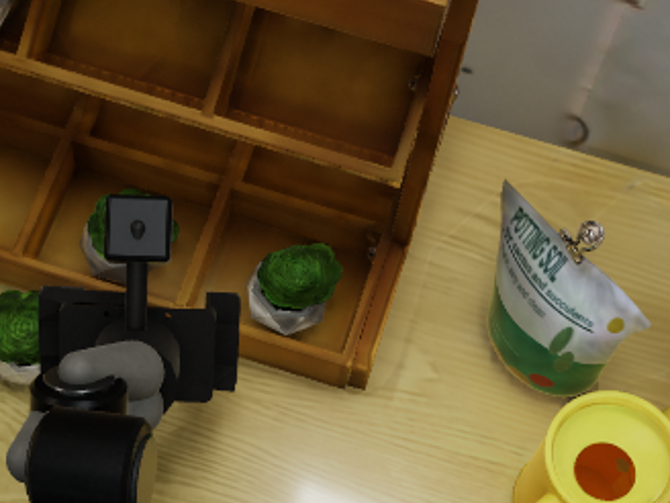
Depth-wise, which is further back, the spot at pixel column 368, row 66 or the spot at pixel column 270, row 174?

the spot at pixel column 270, row 174

Has the yellow watering can at column 581, row 473 got more than 67 cm of space between it and the camera?

yes

Find the depth of the spot at pixel column 662, row 489. I need it in cm.

101.5 cm

Depth estimate for the spot at pixel column 60, row 401, please. I need it in cm.

83.5 cm

Which sits further from the lens, the spot at pixel column 21, row 283 or the spot at pixel column 148, row 252?

the spot at pixel column 21, row 283

